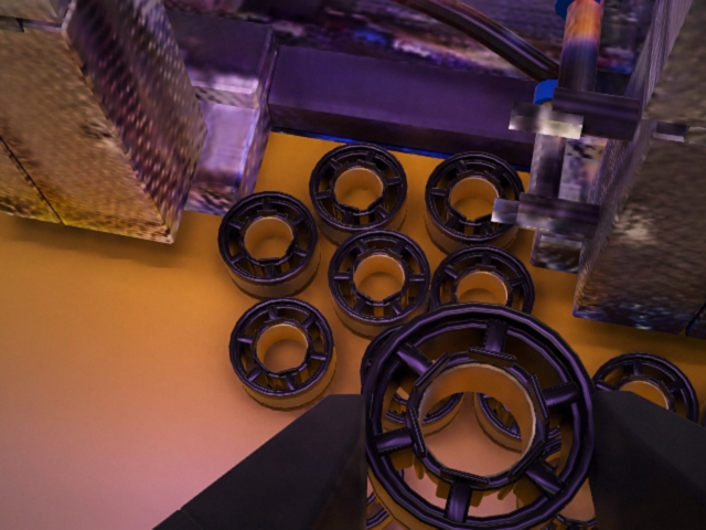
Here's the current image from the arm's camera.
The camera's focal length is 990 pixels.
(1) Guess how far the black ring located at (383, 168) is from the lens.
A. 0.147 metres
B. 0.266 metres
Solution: B
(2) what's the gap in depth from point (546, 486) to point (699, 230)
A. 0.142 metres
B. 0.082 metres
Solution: B
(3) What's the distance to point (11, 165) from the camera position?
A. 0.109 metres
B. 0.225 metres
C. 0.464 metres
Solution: B
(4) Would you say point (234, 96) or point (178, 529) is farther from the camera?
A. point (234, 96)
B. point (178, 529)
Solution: A
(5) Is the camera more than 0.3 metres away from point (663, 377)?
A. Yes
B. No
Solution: B
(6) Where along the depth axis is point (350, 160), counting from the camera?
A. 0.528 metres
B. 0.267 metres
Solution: B
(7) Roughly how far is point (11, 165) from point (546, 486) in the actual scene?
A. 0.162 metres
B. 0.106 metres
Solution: A
